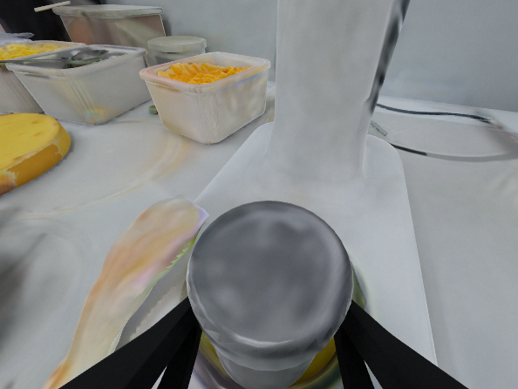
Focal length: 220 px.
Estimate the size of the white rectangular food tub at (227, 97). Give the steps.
Actual span ≈ 21.6 cm
Edges: (157, 110), (267, 84)
Span in the image = √((267 − 157)² + (110 − 84)²) = 113 px
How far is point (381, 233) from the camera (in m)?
0.207
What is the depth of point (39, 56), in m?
0.441
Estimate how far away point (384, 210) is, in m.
0.229
